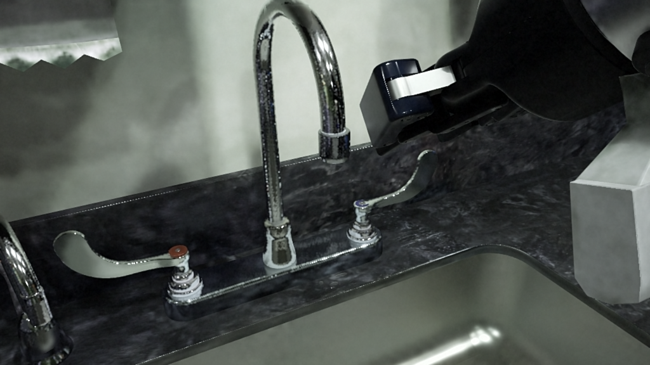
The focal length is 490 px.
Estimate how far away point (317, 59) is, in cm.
32.3
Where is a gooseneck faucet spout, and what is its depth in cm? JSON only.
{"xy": [334, 128], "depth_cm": 33.4}
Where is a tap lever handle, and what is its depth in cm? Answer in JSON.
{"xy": [424, 173], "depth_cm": 57.8}
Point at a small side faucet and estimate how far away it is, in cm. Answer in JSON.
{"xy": [55, 345], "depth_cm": 43.9}
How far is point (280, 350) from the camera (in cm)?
51.5
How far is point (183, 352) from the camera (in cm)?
45.6
